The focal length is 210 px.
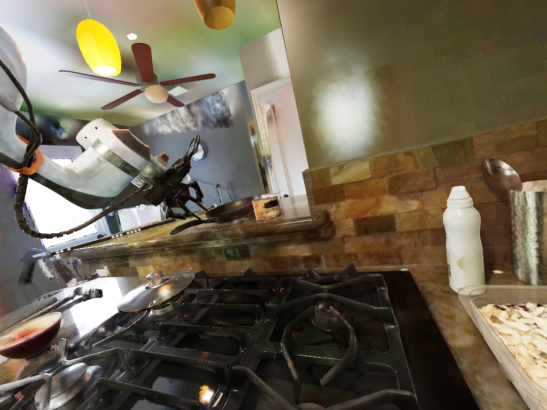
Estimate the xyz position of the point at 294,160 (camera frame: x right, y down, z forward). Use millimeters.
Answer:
(210, -455, 2144)

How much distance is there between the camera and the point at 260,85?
82.55 inches

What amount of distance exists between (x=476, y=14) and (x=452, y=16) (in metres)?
0.040

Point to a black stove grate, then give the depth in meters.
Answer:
(168, 331), 0.423 meters

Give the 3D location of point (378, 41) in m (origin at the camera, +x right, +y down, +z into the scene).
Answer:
(0.237, -0.368, 0.475)

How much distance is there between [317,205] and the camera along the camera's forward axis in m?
0.588

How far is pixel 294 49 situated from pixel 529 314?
663 millimetres

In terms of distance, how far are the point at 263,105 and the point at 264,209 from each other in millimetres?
1814

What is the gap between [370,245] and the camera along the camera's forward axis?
22.04 inches

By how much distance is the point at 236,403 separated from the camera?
271 millimetres

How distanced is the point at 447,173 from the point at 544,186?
151 mm

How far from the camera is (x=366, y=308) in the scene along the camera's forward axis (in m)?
0.350

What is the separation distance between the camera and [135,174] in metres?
0.461

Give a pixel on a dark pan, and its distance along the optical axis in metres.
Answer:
(240,205), 0.842 metres

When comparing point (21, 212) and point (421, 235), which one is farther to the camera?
point (421, 235)

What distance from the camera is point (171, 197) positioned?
61.1cm

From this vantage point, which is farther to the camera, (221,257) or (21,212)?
(221,257)

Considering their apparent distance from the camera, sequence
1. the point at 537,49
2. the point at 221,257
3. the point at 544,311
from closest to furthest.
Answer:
the point at 544,311
the point at 537,49
the point at 221,257

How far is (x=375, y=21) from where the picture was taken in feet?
1.538
